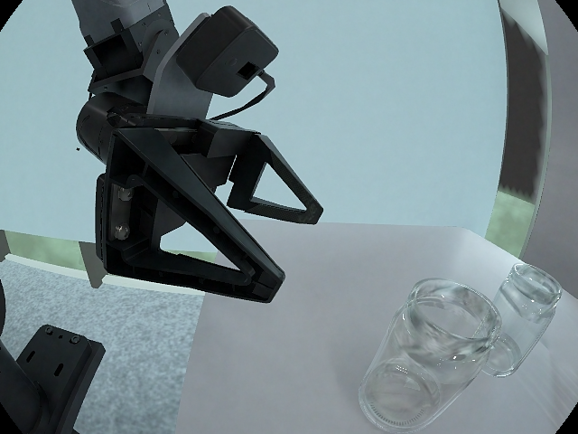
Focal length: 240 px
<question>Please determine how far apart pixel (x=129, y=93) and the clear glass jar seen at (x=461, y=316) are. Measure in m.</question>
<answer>Roughly 0.335 metres.</answer>
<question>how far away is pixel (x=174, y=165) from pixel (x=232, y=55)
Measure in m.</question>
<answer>Roughly 0.061 metres.</answer>
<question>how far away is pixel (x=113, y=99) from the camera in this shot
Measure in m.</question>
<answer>Roughly 0.131 metres.</answer>
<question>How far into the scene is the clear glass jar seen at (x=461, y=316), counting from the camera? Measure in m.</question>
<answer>Roughly 0.139 metres.</answer>
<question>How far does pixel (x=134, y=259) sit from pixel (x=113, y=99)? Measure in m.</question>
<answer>Roughly 0.136 metres.</answer>
